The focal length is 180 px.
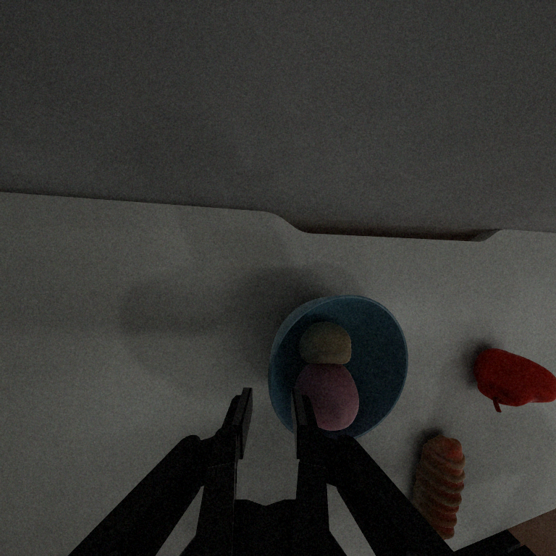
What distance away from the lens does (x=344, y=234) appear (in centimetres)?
38.1

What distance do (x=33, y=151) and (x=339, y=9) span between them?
18.1cm

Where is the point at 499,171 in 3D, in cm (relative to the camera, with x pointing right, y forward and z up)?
(16.1, 13.0, 7.7)

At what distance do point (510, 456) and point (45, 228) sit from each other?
2.687 ft

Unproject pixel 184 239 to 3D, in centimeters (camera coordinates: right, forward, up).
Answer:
(-10.8, 20.7, 4.4)

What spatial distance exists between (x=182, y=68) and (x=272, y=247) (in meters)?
0.171

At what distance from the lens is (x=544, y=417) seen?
370 mm

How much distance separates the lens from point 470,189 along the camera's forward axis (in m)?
0.160

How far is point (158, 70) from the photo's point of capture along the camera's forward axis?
0.213 ft

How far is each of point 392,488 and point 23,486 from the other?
1.184 ft

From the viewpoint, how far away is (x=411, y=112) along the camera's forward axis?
82 mm

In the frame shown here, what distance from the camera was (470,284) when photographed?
30.5 centimetres

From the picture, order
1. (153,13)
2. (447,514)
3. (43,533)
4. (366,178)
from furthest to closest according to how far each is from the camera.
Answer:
(447,514) → (43,533) → (366,178) → (153,13)

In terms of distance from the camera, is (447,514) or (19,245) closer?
(19,245)

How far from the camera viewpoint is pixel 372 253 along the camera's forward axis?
26.1cm

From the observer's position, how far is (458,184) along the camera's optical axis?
0.495 feet

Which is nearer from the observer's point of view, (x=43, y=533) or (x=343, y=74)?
(x=343, y=74)
